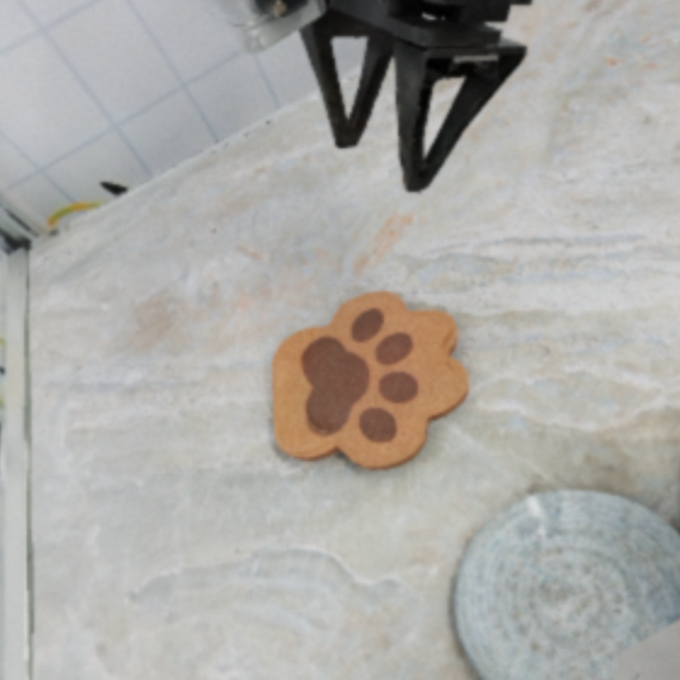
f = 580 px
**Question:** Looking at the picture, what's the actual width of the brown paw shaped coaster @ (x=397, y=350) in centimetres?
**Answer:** 12.4 centimetres

